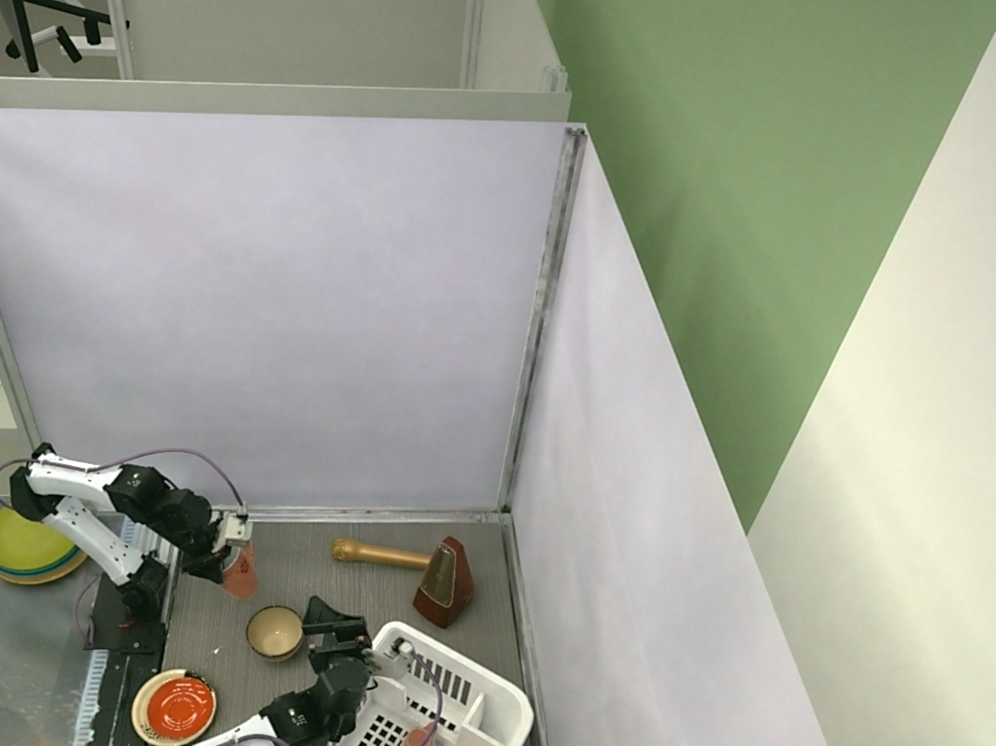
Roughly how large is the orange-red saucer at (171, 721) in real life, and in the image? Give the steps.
Real span: about 12.0 cm
Edges: (155, 732), (204, 684)
Apparent span = sqrt((204 - 155)^2 + (732 - 684)^2) = 69 px
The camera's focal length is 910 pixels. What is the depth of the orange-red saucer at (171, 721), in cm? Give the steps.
Distance from the camera = focal length * real span / apparent span = 910 * 12.0 / 69 = 158.3 cm
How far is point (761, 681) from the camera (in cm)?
84.3
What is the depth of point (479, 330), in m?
1.791
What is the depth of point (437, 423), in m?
1.966
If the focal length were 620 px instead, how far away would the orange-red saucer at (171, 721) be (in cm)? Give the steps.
Distance from the camera = focal length * real span / apparent span = 620 * 12.0 / 69 = 107.8 cm
